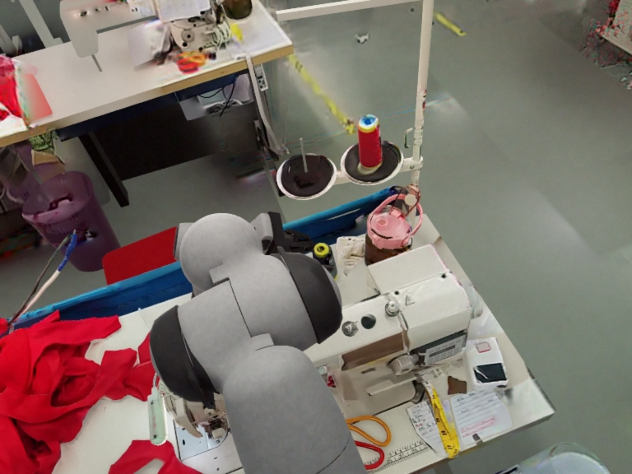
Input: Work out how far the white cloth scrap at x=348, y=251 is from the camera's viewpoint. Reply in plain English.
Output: 121.0 cm, roughly.
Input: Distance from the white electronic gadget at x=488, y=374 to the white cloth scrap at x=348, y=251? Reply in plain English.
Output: About 41.4 cm apart.
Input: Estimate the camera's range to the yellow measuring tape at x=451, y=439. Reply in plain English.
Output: About 93.5 cm.
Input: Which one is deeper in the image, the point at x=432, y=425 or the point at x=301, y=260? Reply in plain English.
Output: The point at x=432, y=425 is deeper.
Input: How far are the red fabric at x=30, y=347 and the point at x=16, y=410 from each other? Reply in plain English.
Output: I'd say 13.0 cm.
